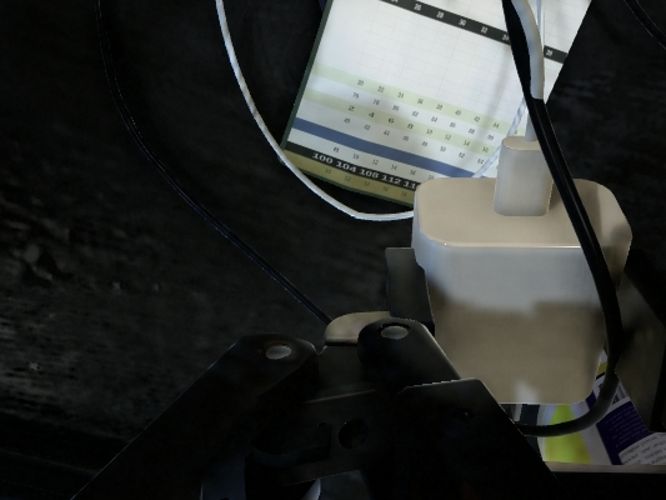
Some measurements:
Prompt: Say the depth of the black cable at (x=616, y=331). A rough figure will do.
Response: About 6 inches

Prompt: Between the white cable at (x=284, y=156) and point (x=560, y=306), what's the distance? A rough figure will do.
Response: About 8 inches

Prompt: Which one is closer to the lens, the white cable at (x=284, y=156) or point (x=339, y=344), in this image?
Response: Point (x=339, y=344)

Prompt: How far does point (x=474, y=130) lie from the point of view of this shot? A rough figure will do.
Response: About 13 inches

Prompt: i need the depth for point (x=9, y=96)
A rough figure will do.
Response: About 13 inches

Prompt: Of point (x=300, y=176) and point (x=472, y=475), which has the smaller depth?
Response: Point (x=472, y=475)

Prompt: In this picture, how far from the camera is point (x=40, y=218)? A rough figure will do.
Response: About 14 inches

Prompt: From where this photo was taken, how far away is point (x=560, y=306)? A rough figure will do.
Response: About 6 inches

